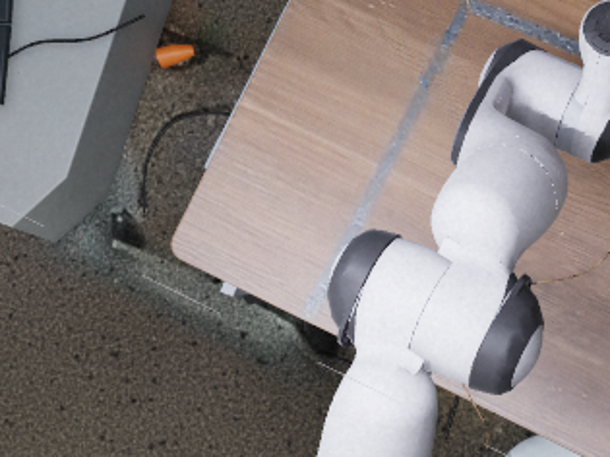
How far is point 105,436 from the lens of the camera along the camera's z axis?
334.9cm

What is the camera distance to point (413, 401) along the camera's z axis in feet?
5.81

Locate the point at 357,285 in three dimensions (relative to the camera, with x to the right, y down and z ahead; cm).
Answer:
(5.0, 5.5, 179.9)

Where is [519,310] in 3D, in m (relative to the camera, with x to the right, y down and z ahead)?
(0.204, 0.078, 1.772)

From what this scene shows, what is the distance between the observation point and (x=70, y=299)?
3.41 m

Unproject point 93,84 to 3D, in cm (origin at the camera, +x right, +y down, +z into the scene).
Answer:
(-36.1, -24.7, 324.8)

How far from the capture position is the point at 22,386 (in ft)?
11.17

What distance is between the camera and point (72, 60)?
3.27 metres

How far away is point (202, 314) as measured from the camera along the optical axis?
334.2cm

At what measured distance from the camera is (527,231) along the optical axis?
181.6cm

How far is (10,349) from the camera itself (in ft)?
11.22

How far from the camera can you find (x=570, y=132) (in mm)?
2066
